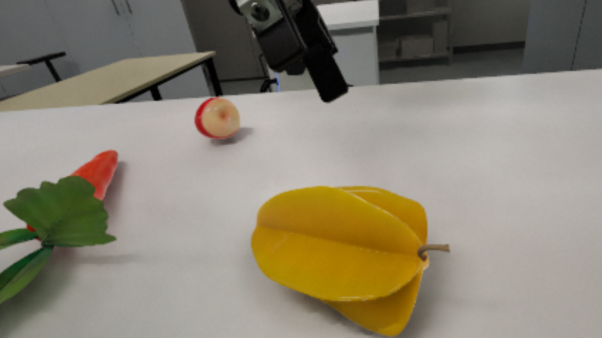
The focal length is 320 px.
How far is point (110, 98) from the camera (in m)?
0.914
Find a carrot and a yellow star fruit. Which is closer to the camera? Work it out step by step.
Carrot: at (80, 223), depth ~ 23.0 cm
Yellow star fruit: at (367, 242), depth ~ 17.4 cm
Compare the depths: 17.4 < 23.0
Closer: yellow star fruit
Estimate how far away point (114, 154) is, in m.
0.391
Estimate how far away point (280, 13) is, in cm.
16.6
